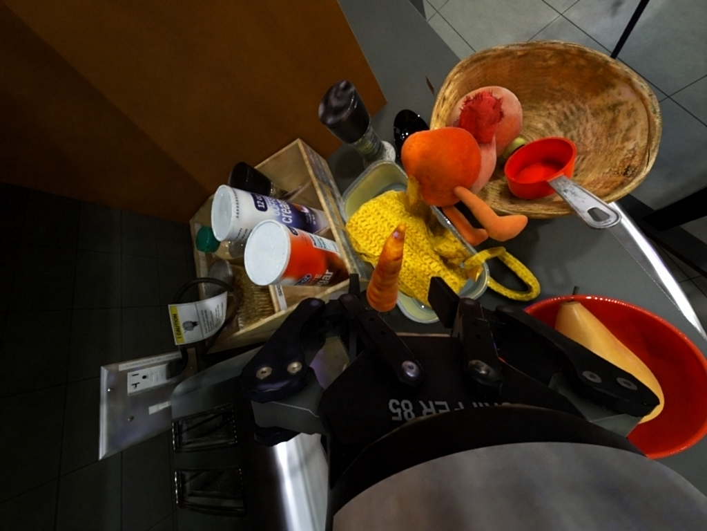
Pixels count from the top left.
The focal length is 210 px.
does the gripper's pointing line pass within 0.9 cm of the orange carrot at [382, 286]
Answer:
no
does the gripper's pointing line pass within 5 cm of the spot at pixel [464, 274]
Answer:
no
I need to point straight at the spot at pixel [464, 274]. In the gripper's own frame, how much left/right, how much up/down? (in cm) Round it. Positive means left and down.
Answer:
[-11, 3]
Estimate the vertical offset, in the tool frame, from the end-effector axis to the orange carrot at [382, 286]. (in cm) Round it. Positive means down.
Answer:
2
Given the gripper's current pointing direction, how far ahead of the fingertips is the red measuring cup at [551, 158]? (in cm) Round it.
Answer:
13
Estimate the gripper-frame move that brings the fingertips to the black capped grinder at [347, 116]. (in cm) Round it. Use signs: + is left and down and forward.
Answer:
[4, -16, 16]
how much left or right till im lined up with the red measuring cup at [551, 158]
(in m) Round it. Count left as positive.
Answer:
-0.20
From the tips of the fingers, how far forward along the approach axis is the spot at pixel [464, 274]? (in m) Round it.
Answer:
0.09
